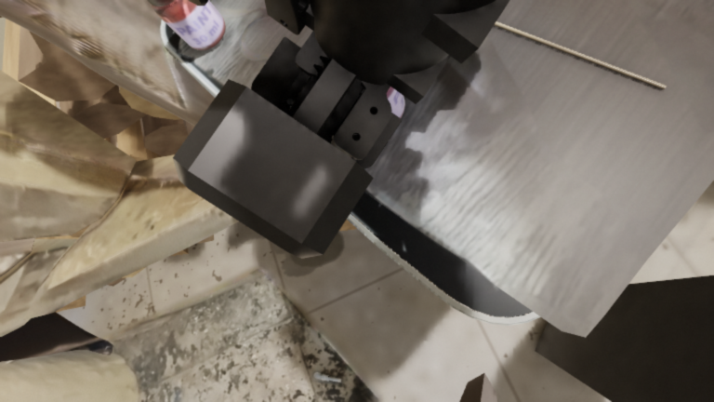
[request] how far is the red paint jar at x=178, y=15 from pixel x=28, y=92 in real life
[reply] 44.6 cm
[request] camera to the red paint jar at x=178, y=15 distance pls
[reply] 26.8 cm
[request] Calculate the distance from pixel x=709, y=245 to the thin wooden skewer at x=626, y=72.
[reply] 79.4 cm
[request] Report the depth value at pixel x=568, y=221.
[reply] 20.9 cm
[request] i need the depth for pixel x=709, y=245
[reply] 76.4 cm
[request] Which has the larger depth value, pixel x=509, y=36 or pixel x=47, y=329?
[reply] pixel x=47, y=329
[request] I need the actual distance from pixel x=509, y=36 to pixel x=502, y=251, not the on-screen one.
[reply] 13.8 cm
